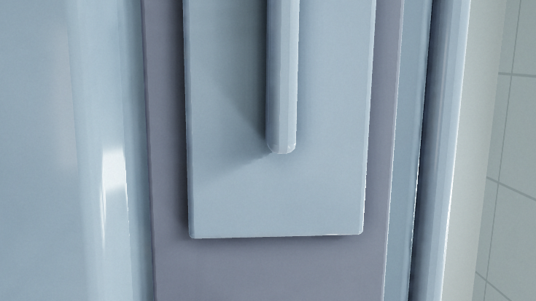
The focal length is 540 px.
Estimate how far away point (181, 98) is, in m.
0.143
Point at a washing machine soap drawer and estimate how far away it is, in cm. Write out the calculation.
Position in the image: (246, 138)
Opposite edges: (184, 83), (371, 83)
Apparent size = 371 - 184 = 187 px
Actual size ≈ 4.9 cm
Distance = focal length * actual size / apparent size = 540 * 4.9 / 187 = 14.1 cm
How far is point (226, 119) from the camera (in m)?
0.141
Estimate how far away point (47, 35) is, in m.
0.122
